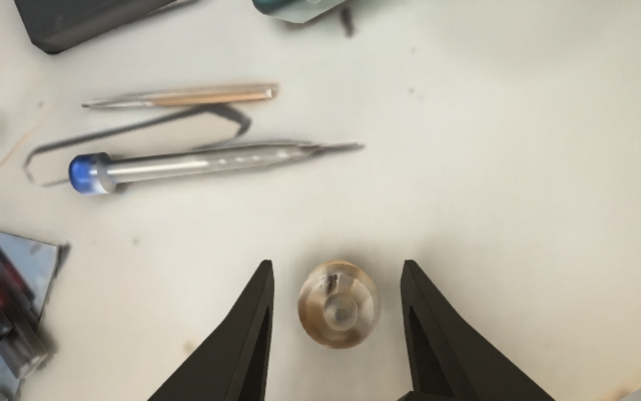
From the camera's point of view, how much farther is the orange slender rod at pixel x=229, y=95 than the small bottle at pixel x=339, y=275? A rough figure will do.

0.05 m

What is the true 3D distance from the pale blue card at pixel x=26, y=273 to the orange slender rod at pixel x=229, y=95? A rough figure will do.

0.12 m

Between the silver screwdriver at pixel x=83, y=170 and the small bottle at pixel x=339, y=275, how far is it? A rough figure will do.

0.11 m

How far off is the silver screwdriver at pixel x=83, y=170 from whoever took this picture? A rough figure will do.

0.16 m

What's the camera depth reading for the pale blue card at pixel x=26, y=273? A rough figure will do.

0.17 m

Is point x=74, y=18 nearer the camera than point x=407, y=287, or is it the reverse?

Point x=407, y=287

